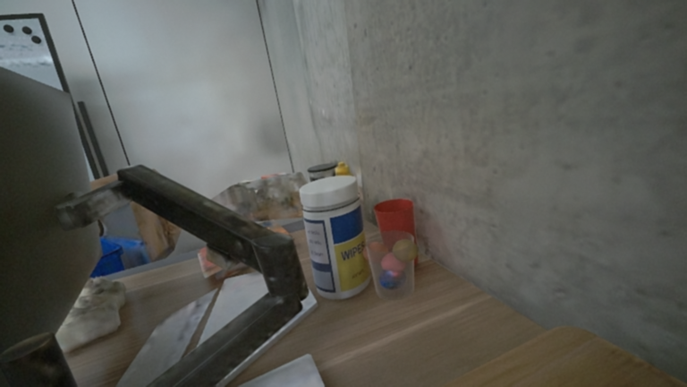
- Which is the more faraway one, point (99, 374) or point (273, 235)?
- point (99, 374)
- Report the depth value at point (38, 270). No need to be exact. Spell it out.
- thirty-seven centimetres
- Is point (484, 212) farther from the camera than point (38, 374)? Answer yes or no.
- yes
- Is point (363, 179) nearer to the point the photo was taken from than point (343, 186)? Answer yes or no.
- no
- How distant is point (273, 235) from point (484, 212)? No need to be exact. Spell it out.
- thirty-two centimetres
- Q: distance between point (363, 179) and point (99, 374)? No need to be exact. Spell it out.
- sixty-nine centimetres
- how far is it point (343, 186) to point (38, 374)
No need to be exact. Spell it out.
- forty-two centimetres
